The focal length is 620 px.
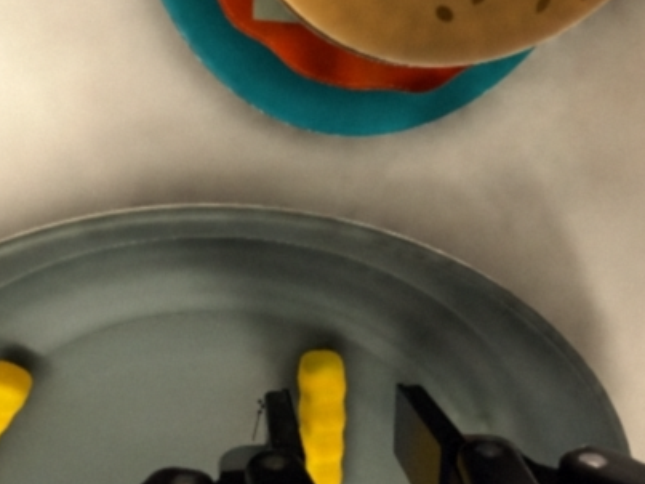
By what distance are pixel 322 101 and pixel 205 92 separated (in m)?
0.03

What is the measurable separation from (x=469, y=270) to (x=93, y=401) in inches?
4.36

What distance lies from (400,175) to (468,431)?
86 mm

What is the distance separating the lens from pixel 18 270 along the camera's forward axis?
13.7 cm

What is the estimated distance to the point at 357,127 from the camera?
6.05 inches

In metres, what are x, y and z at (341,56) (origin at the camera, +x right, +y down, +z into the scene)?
(0.003, -0.037, 0.136)

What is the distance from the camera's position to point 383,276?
169mm

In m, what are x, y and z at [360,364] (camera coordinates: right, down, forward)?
(0.011, 0.036, 0.182)

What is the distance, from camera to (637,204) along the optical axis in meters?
0.18

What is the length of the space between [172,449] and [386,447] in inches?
2.68

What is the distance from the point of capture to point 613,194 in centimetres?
18.2

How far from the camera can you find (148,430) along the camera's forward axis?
17.8cm

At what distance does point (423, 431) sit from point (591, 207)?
81 millimetres

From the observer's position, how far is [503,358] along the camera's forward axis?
0.18 meters

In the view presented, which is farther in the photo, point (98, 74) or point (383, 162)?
point (383, 162)

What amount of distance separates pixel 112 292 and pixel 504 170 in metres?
0.11

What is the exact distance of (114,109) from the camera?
150 millimetres

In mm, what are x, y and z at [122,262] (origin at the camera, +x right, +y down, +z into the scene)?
(-52, 5, 157)

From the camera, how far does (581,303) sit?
0.636 ft
